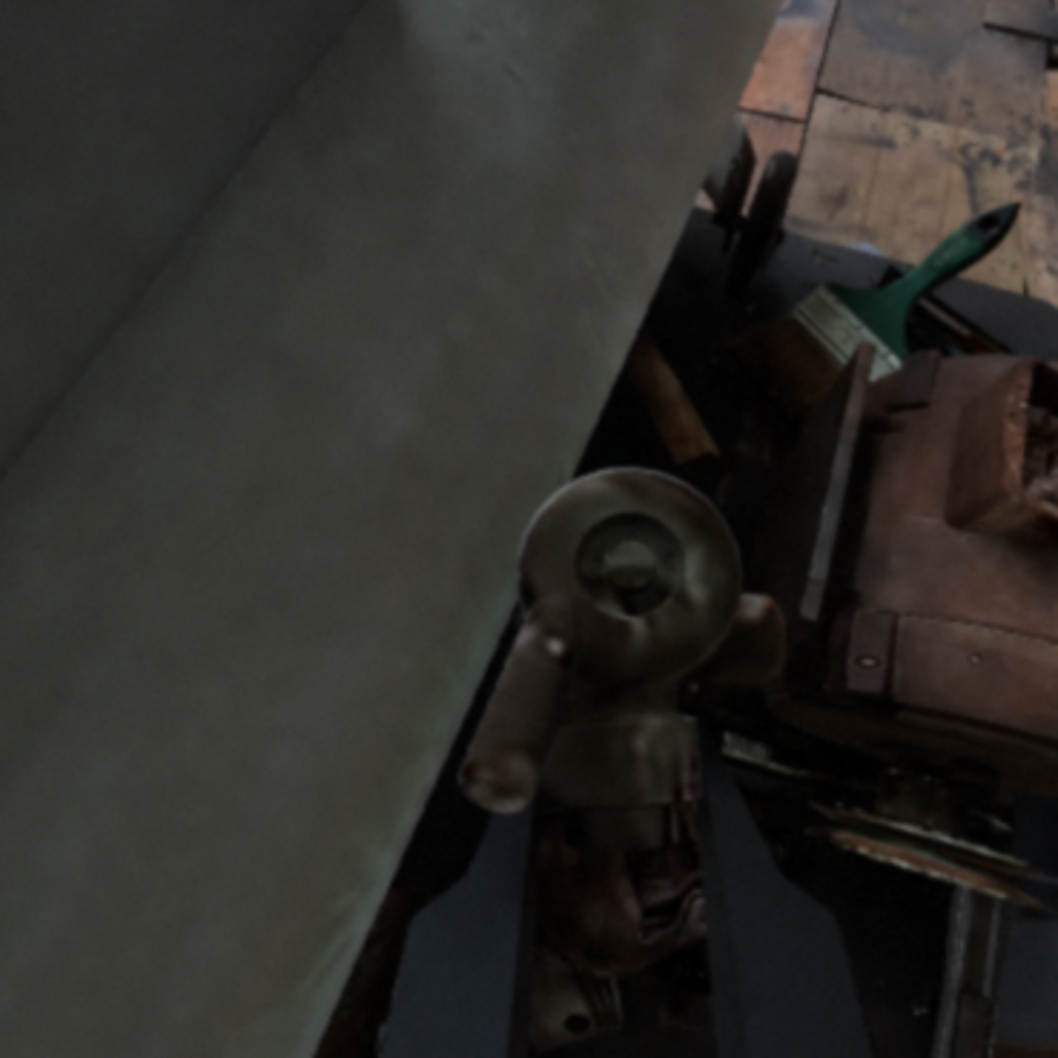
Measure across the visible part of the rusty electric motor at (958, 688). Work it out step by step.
Physical size ≈ 24.3 cm
Edge pixels: (941, 879), (988, 355)
Apparent size = sqrt((988 - 941)^2 + (879 - 355)^2) = 526 px
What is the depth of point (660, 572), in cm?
9.2
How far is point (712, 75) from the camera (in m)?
0.247
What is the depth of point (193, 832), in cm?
11.8
